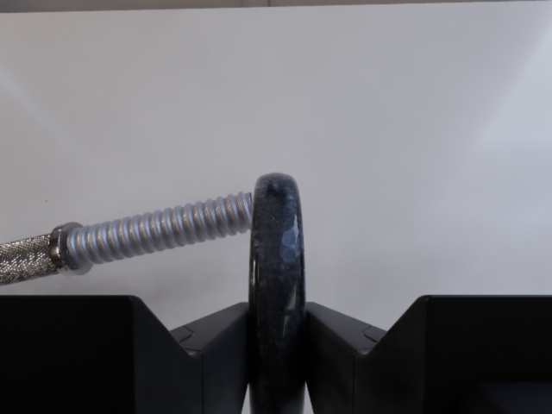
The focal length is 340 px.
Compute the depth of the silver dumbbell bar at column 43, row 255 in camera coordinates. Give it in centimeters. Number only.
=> 19.1
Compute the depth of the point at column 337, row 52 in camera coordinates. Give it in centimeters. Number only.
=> 33.9
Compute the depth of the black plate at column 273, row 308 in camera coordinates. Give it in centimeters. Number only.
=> 8.3
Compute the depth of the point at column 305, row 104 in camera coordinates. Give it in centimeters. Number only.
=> 30.9
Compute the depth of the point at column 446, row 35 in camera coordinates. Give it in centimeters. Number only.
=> 33.1
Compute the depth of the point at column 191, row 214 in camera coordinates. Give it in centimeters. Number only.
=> 19.0
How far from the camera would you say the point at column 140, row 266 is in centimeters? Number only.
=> 24.8
